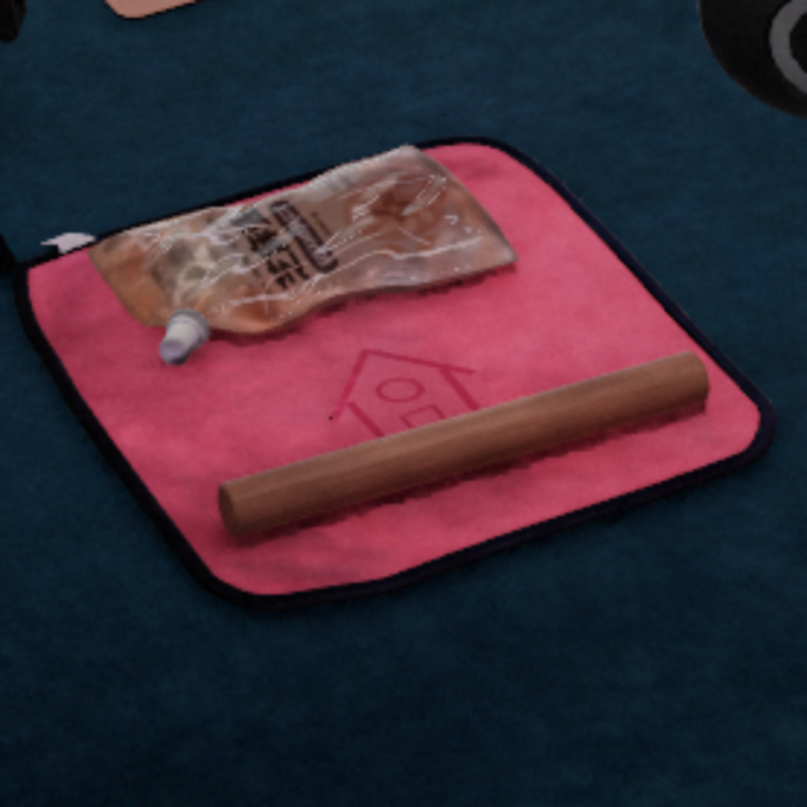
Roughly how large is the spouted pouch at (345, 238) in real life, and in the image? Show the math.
Physical size: about 18.1 cm
Opposite edges: (125, 307), (477, 198)
Size in the image = sqrt((477 - 125)^2 + (307 - 198)^2) = 368 px
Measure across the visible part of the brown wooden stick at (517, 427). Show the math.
Physical size: about 23.8 cm
Opposite edges: (221, 512), (707, 373)
Size in the image = sqrt((707 - 221)^2 + (512 - 373)^2) = 505 px
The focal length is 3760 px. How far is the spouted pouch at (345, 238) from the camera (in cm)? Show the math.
Depth = focal length * physical size / size in the image = 3760 * 18.1 / 368 = 184.9 cm
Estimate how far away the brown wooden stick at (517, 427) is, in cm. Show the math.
Depth = focal length * physical size / size in the image = 3760 * 23.8 / 505 = 177.2 cm
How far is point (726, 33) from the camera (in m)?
1.266
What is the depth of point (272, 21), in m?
2.035
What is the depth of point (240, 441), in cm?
172.4
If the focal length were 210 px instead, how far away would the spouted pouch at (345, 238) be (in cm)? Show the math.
Depth = focal length * physical size / size in the image = 210 * 18.1 / 368 = 10.3 cm
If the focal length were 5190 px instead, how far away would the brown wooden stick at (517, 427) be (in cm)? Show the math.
Depth = focal length * physical size / size in the image = 5190 * 23.8 / 505 = 244.6 cm
